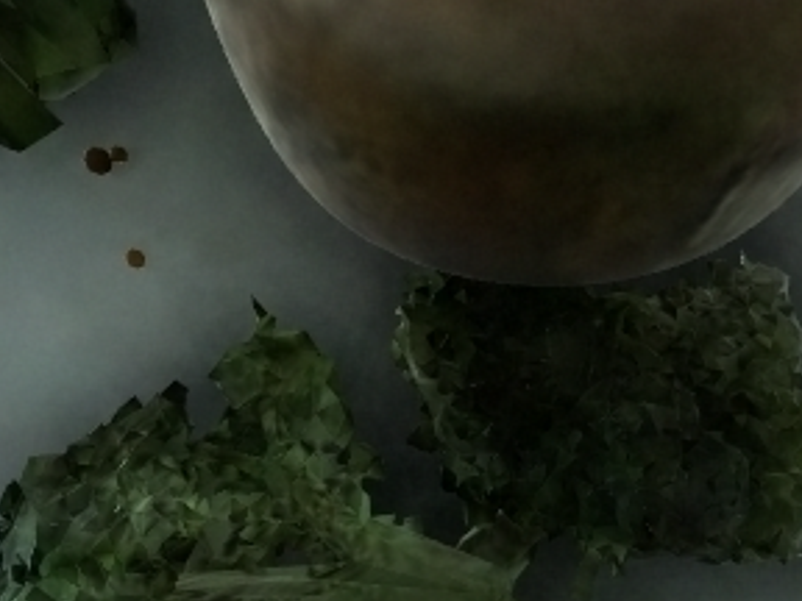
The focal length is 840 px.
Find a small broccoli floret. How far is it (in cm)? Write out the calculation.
Position in the image: (627, 399)
Edge pixels: (624, 286), (640, 558)
Span in the image = sqrt((640 - 624)^2 + (558 - 286)^2) = 272 px
Real span: about 2.5 cm
Depth = focal length * real span / span in the image = 840 * 2.5 / 272 = 7.7 cm
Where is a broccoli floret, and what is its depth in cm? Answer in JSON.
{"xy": [123, 557], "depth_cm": 6.7}
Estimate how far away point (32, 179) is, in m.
0.094
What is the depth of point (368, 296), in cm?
9.4
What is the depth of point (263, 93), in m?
0.061
